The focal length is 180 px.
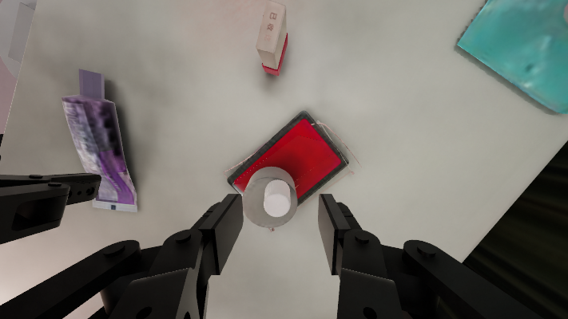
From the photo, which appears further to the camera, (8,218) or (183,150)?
(183,150)

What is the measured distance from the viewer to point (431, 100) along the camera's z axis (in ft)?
0.67

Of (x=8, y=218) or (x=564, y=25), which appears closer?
(x=8, y=218)

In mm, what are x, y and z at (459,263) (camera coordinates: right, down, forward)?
(52, 31, 51)

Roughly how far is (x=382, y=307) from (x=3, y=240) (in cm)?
16.2

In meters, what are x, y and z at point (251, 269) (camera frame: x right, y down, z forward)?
(-0.044, 0.154, 0.256)

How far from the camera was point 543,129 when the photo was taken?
0.21 m

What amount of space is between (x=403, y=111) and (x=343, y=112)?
2.77 inches

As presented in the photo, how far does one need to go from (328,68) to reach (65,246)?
40.4 centimetres

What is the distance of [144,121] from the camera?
218 mm

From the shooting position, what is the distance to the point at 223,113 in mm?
213

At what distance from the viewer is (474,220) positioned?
0.23m

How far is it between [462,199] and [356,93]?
0.20 m

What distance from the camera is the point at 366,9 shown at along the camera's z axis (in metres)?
0.19

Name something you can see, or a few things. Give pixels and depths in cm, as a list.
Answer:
- stamp [272,57]: 14.9 cm
- purple toothpaste tube [97,152]: 20.0 cm

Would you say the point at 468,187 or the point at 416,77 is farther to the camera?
the point at 468,187

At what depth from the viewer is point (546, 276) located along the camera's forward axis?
0.882 ft

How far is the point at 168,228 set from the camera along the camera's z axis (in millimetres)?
245
